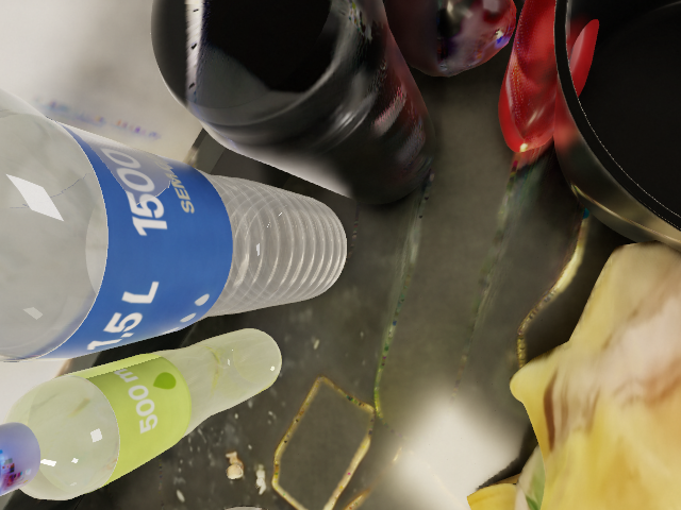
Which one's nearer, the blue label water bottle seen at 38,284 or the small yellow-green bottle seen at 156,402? blue label water bottle
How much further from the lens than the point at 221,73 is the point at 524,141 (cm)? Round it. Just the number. 13
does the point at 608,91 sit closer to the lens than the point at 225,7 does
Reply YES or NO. NO
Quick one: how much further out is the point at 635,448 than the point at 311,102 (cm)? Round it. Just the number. 3
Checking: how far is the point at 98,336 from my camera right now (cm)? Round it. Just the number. 15
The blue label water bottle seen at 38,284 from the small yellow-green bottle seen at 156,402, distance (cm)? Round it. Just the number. 14
